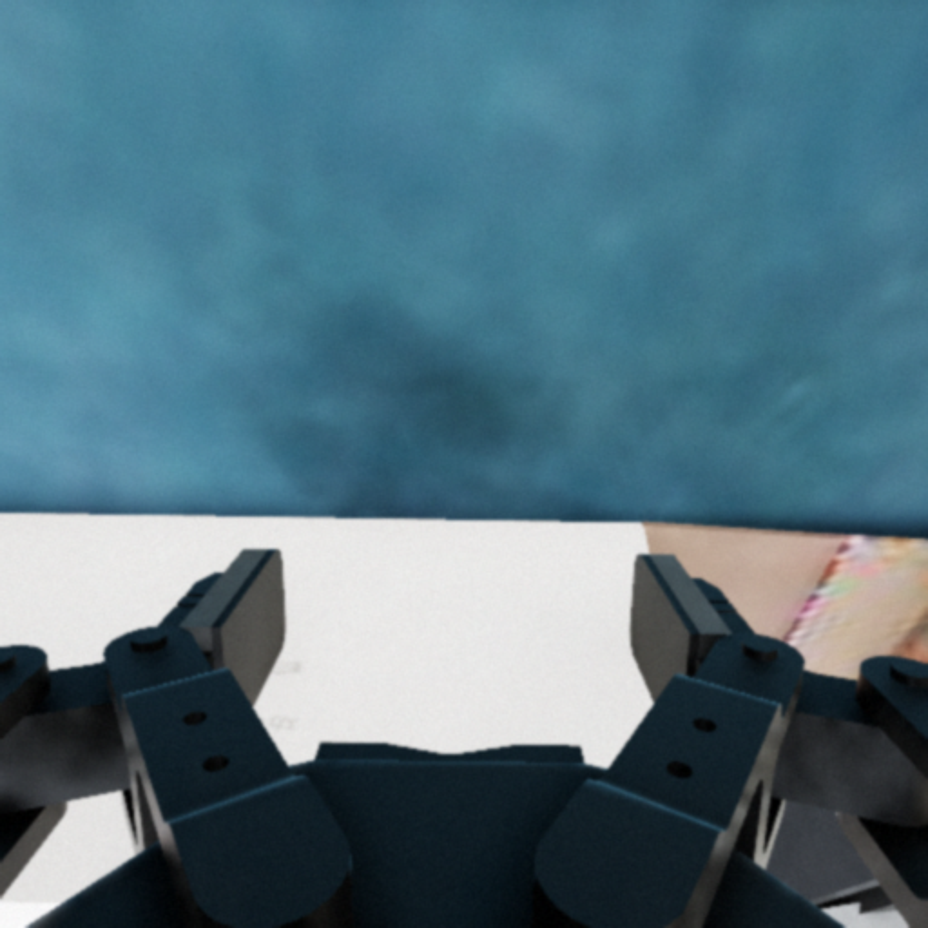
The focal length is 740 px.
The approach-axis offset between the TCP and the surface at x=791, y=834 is 24.1 centimetres.
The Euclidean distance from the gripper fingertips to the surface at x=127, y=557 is 8.0 centimetres.
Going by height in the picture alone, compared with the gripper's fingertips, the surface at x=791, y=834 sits lower.
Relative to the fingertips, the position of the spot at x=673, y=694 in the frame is lower.
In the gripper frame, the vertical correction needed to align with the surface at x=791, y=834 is 26.7 centimetres down.
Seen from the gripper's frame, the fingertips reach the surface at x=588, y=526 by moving 3.1 centimetres to the right, 0.4 centimetres up and 2.9 centimetres forward.
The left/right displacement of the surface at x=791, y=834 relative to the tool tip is 19.9 centimetres to the right.
